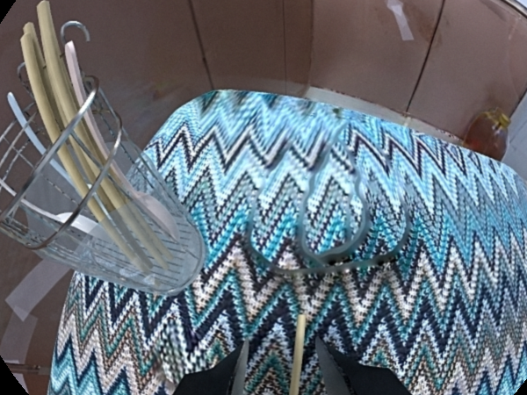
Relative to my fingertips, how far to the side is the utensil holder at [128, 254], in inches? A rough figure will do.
That's 3 inches left.

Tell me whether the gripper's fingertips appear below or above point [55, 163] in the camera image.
The gripper's fingertips appear below point [55, 163] in the camera image.

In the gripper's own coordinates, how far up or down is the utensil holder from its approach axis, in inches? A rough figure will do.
Looks like 1 inch up.

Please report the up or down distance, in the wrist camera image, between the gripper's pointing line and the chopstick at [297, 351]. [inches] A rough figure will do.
A correction of 2 inches down.

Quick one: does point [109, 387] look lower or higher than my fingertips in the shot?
Point [109, 387] is lower in the shot.

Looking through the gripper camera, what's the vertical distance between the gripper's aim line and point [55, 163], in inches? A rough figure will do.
A correction of 3 inches up.

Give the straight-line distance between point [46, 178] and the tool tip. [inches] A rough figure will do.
Estimated at 9 inches.

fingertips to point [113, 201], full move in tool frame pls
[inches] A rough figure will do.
You'd move 4 inches left, 2 inches up and 1 inch forward.

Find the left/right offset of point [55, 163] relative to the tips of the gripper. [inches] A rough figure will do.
It comes to 7 inches left.

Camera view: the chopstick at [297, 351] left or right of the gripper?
Right, as far as I can tell.

